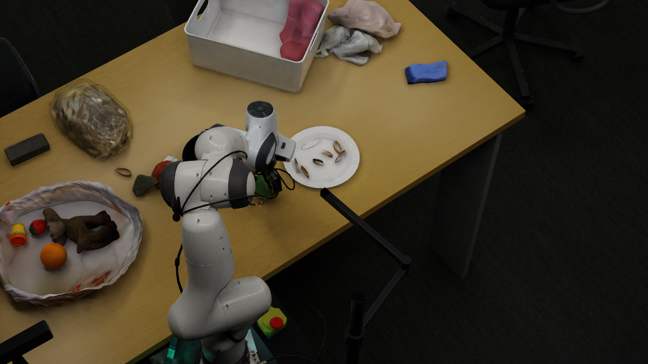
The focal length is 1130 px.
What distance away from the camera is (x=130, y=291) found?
10.123 ft

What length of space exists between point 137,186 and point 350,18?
87.0 cm

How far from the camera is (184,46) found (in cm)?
358.2

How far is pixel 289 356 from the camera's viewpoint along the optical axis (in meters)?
2.994

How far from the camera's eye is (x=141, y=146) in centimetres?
335.9

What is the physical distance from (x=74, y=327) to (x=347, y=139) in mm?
964

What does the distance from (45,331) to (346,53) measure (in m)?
1.492

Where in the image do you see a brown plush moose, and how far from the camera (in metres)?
(53, 222), 3.149 metres

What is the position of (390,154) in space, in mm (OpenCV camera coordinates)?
(197, -81, 3361)

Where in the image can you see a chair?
[525, 98]

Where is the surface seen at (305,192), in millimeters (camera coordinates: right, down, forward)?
(-55, 32, 3279)

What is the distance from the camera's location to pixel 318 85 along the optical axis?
11.500ft

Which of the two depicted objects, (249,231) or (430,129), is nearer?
(249,231)

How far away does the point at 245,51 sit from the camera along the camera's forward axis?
338.7 cm

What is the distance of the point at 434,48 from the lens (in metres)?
3.600

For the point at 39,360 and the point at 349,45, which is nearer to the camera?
the point at 39,360

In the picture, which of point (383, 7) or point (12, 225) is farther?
point (383, 7)

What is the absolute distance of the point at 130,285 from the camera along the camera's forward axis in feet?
10.158

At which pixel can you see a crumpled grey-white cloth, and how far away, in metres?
[347, 45], 3.544 metres

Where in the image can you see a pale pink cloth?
(353, 16)

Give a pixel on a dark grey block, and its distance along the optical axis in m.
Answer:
[38,147], 3.316 m

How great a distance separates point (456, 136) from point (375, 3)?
0.557m
